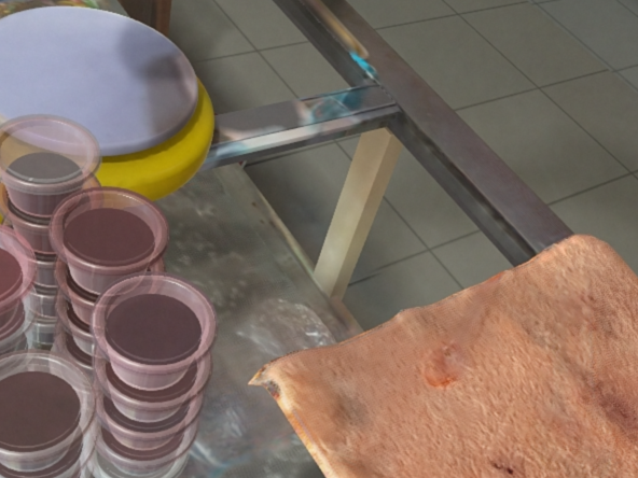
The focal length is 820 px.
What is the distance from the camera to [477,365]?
0.473 meters

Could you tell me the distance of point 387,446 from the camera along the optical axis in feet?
1.384

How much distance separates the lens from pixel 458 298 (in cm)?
50.6

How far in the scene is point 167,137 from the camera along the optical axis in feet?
1.671

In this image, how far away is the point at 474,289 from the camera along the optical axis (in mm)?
515

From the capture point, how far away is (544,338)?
50.0 centimetres

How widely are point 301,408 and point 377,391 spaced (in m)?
0.046

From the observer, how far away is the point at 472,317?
19.61 inches

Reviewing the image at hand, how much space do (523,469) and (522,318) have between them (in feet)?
0.351

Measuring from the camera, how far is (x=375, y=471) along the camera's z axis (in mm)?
410

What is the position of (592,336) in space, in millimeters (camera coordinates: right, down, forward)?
(170, 61, 511)

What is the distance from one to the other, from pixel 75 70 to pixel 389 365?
0.890 ft

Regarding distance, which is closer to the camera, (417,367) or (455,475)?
(455,475)

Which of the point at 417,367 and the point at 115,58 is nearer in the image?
the point at 417,367

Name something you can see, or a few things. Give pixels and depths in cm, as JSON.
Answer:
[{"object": "lidded cup", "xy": [78, 229], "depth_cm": 32.9}]

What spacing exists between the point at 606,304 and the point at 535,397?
10.1cm

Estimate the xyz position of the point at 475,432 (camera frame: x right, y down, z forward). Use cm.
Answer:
(8.5, 10.4, 44.1)

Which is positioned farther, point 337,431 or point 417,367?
point 417,367
